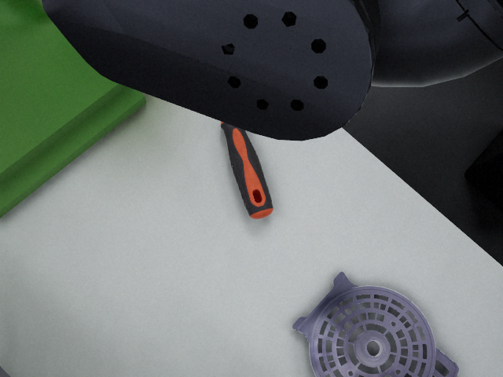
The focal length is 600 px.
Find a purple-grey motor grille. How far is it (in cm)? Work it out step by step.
Location: (315, 320)
Edge pixels: (293, 324), (428, 324)
Span in pixels = 428 - 293 = 135 px
Actual span ~ 12.4 cm
Distance = focal length * actual span / span in pixels = 600 * 12.4 / 135 = 55.1 cm
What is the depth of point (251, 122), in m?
0.262
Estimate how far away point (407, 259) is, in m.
0.589
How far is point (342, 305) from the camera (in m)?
0.578
